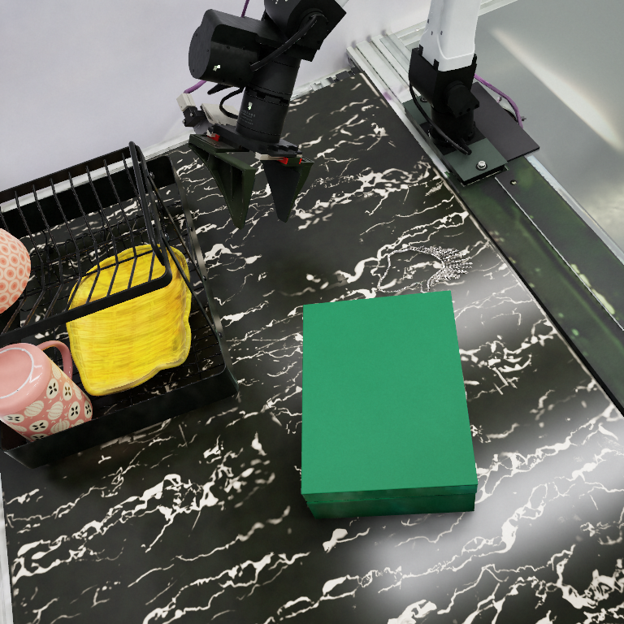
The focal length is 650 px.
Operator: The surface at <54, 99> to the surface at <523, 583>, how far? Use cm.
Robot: It comes to 96.4 cm.
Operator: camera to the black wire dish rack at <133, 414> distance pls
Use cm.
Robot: I'd estimate 76.2 cm.
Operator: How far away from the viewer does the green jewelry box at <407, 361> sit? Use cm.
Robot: About 70.7 cm.
